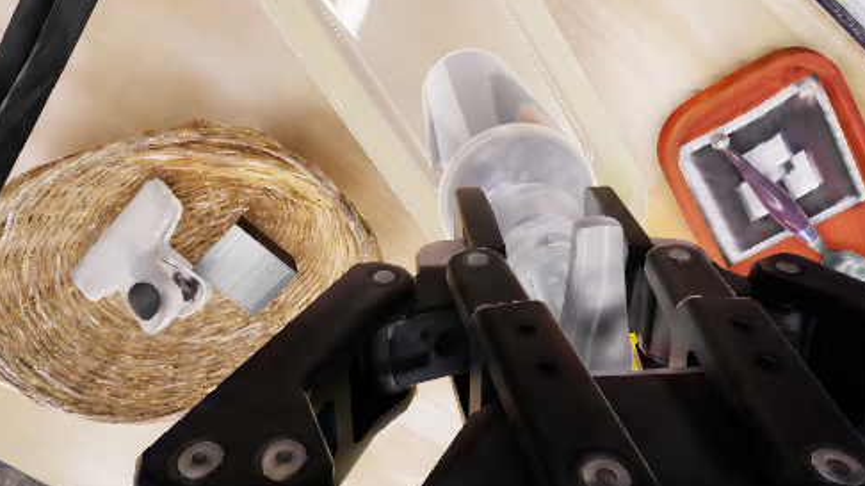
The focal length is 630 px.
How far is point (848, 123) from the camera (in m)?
0.384
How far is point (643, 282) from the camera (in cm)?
12.8
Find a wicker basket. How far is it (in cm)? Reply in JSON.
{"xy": [223, 162], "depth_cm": 32.8}
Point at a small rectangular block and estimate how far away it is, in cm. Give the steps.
Position in the image: (250, 260)
Edge pixels: (215, 241), (279, 293)
Size in pixels = √((279 − 215)² + (293 − 241)²) = 82 px
Real size ≈ 4.8 cm
Distance = focal length × real size ÷ size in pixels = 630 × 4.8 ÷ 82 = 36.9 cm
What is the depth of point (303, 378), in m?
0.089
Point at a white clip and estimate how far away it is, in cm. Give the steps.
Position in the image: (129, 243)
Edge pixels: (109, 226), (202, 305)
Size in pixels = √((202 − 109)² + (305 − 226)²) = 122 px
Real size ≈ 7.1 cm
Distance = focal length × real size ÷ size in pixels = 630 × 7.1 ÷ 122 = 36.7 cm
